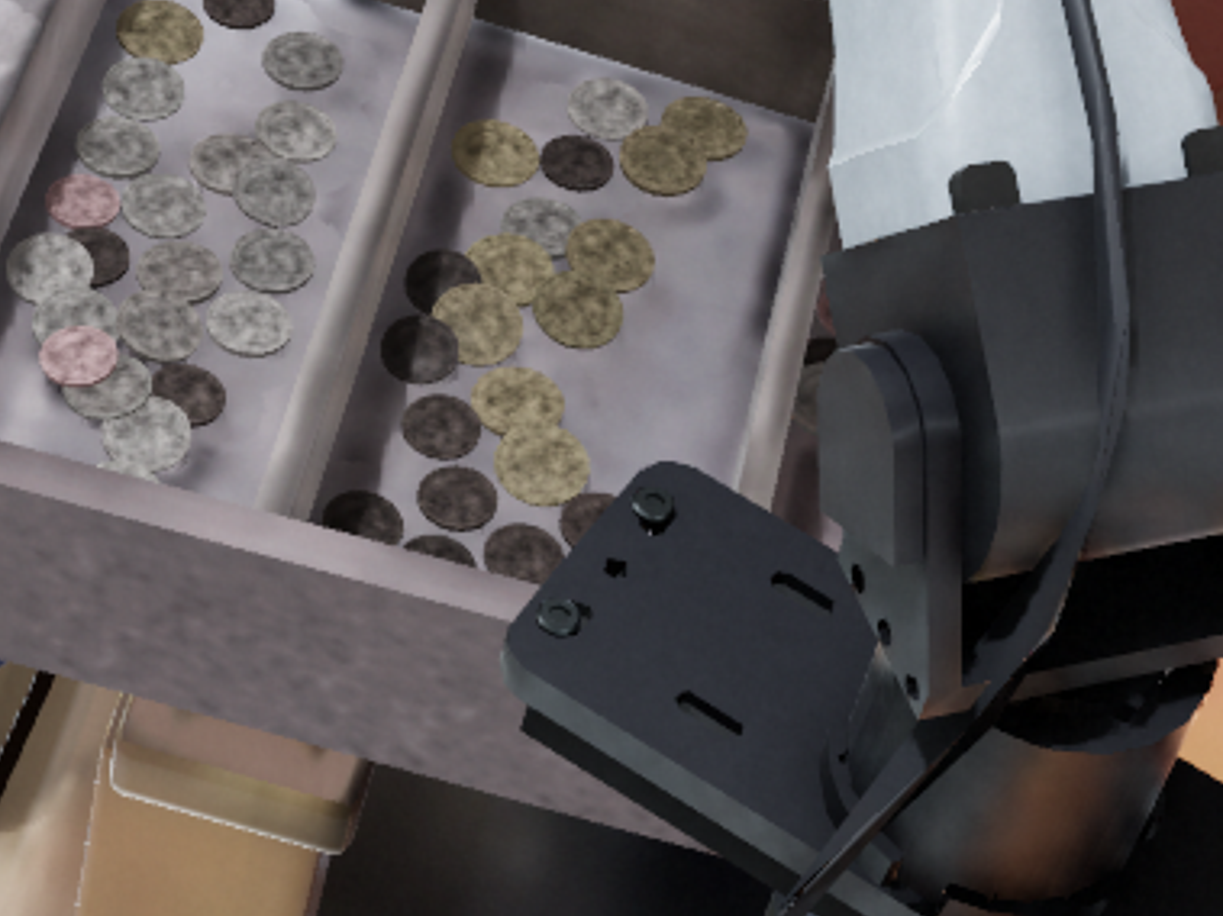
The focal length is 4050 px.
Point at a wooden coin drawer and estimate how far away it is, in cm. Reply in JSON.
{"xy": [195, 562], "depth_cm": 96.5}
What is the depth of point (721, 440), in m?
1.08
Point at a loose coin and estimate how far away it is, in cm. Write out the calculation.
Location: (521, 453)
Endpoints: (493, 464), (589, 464)
Size in pixels = 589 - 493 = 96 px
True size ~ 2.5 cm
Depth = focal length * true size / size in pixels = 4050 * 2.5 / 96 = 105.5 cm
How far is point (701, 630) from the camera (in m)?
0.85
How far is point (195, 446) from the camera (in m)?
1.05
